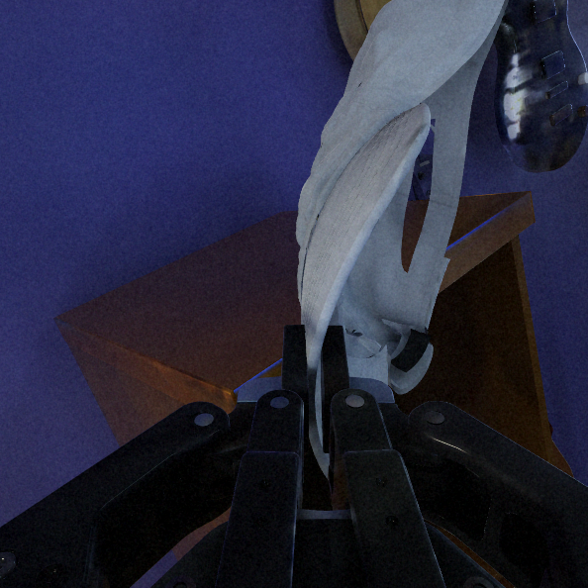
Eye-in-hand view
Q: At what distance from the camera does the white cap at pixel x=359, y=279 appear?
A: 13.1 in or so.
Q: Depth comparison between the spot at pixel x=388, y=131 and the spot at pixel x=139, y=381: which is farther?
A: The spot at pixel x=139, y=381.
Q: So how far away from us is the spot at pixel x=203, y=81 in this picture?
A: 29.5 in, roughly.
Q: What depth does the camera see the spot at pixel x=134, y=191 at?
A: 27.4 in from the camera.
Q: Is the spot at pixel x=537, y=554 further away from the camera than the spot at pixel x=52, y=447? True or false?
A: false
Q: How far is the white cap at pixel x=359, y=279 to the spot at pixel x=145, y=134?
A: They're about 19.1 in apart.
